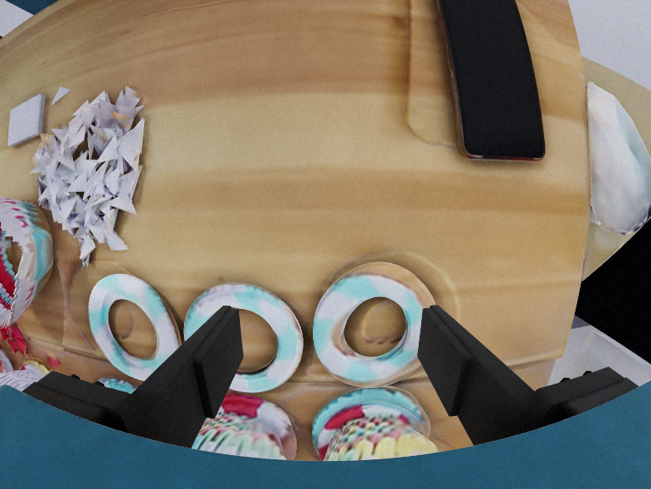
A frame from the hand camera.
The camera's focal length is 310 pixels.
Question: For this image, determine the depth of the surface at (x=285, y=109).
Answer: About 7.9 in

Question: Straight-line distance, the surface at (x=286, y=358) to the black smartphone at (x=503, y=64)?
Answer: About 10.9 in

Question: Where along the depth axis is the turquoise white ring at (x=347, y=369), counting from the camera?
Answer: About 8.4 in

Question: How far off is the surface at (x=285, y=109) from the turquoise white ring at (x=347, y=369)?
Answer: About 7.5 in

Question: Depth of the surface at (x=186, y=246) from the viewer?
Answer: About 8.5 in

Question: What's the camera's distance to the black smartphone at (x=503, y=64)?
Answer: About 7.1 in

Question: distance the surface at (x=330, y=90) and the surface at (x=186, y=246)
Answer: About 6.1 in

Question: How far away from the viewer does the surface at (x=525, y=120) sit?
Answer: About 7.3 in

